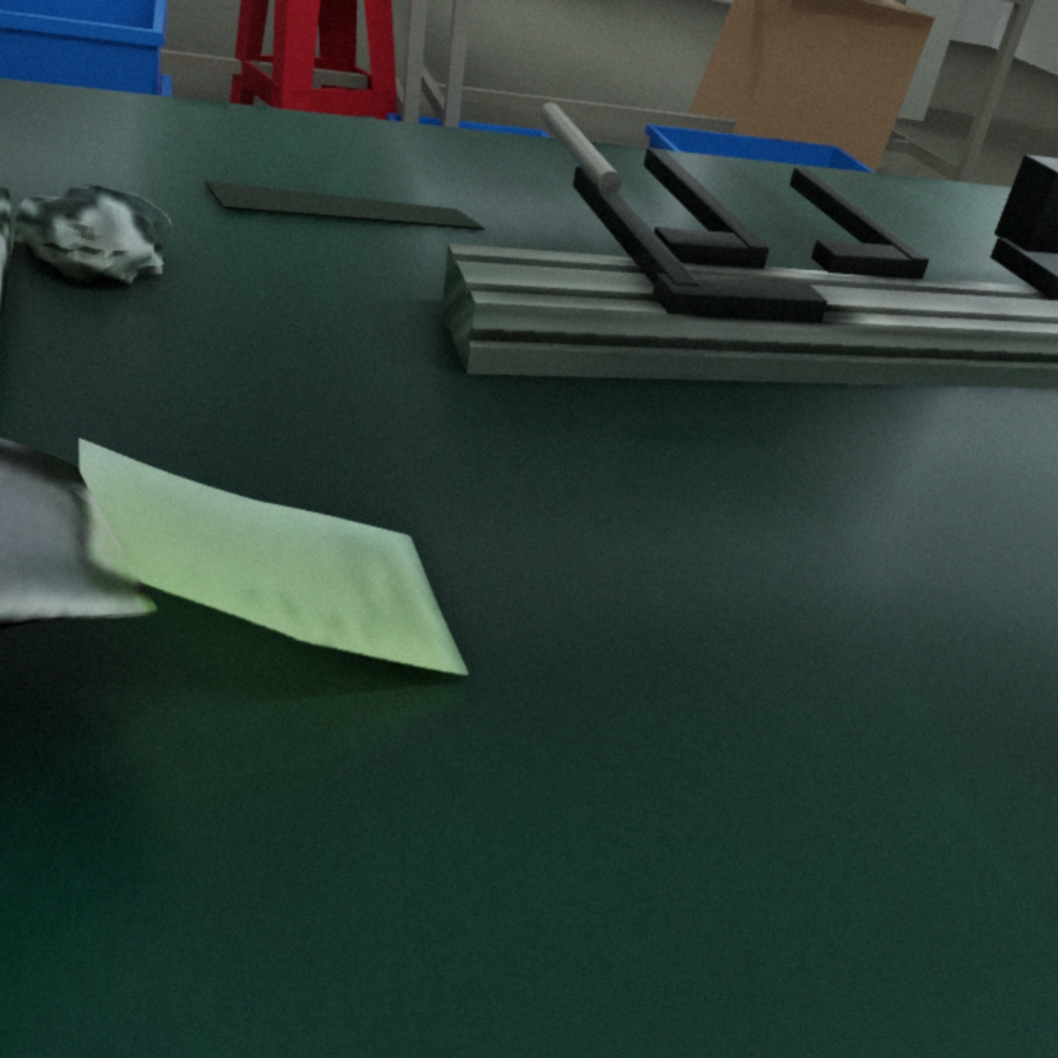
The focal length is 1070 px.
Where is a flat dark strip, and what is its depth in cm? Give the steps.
Position in the image: (427, 214)
Endpoints: (213, 194), (477, 223)
Size in pixels = sqrt((477 - 213)^2 + (223 - 194)^2) = 266 px
Real size: about 13.1 cm
Distance from the camera = focal length * real size / size in pixels = 1070 * 13.1 / 266 = 52.7 cm
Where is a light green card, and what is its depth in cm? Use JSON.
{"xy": [340, 579], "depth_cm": 28.7}
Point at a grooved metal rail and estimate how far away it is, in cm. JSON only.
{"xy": [675, 318], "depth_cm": 44.8}
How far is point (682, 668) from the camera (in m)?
0.309
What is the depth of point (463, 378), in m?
0.430
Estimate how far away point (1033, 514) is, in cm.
42.8
